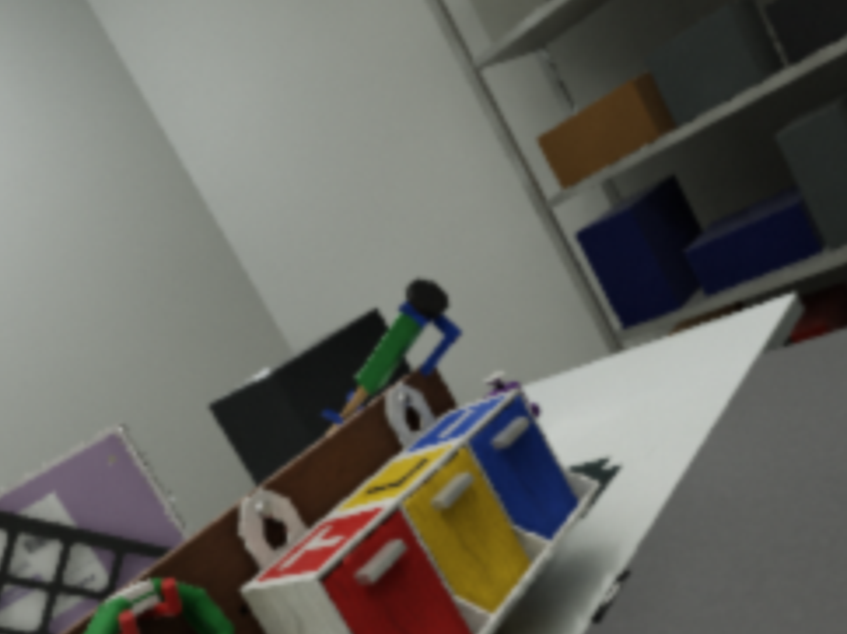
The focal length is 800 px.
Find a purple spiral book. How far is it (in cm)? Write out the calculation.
Pixel: (64, 488)
Opposite edges: (82, 528), (103, 430)
Size in the image = √((103 - 82)² + (528 - 430)²) = 100 px
Actual size ≈ 8.7 cm
Distance from the camera = focal length × actual size / size in the image = 800 × 8.7 / 100 = 69.6 cm
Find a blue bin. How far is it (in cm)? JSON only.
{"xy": [544, 495], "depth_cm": 56.5}
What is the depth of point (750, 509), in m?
0.545
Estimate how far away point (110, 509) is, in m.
0.696
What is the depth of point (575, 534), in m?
0.656
